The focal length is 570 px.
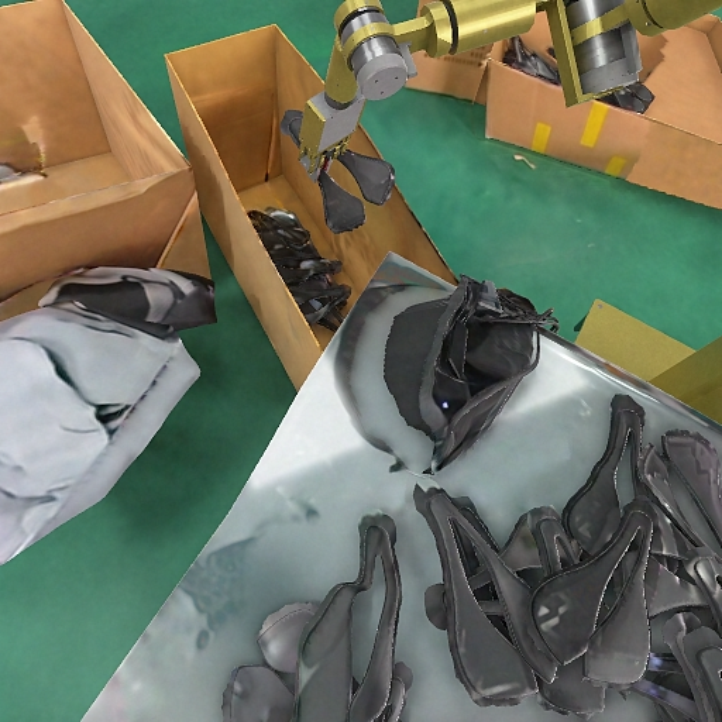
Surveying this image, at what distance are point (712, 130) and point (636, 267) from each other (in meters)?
0.602

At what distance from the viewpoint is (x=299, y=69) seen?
1.422 meters

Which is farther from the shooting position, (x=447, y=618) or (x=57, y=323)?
(x=57, y=323)

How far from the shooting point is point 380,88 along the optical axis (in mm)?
709

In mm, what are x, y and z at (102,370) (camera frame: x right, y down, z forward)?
(-512, 18, 1134)

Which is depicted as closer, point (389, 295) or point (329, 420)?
point (329, 420)

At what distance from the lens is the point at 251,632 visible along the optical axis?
2.267 ft

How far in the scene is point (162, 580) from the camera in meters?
1.407

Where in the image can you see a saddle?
[598, 499]

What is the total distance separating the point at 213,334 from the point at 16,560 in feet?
2.449

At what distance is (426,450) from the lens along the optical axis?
2.616ft

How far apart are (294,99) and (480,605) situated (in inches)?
52.96

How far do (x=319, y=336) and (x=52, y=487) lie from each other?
84.1 cm

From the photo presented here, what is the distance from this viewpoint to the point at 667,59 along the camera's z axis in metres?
2.127

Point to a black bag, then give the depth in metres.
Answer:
(450, 357), 0.762 metres

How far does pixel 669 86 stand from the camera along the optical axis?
2073 mm

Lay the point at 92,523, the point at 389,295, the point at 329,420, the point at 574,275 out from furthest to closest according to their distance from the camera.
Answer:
1. the point at 574,275
2. the point at 92,523
3. the point at 389,295
4. the point at 329,420

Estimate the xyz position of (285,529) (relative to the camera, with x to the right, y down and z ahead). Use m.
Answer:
(-0.097, 0.218, 0.740)

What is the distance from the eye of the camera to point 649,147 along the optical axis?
192.9 cm
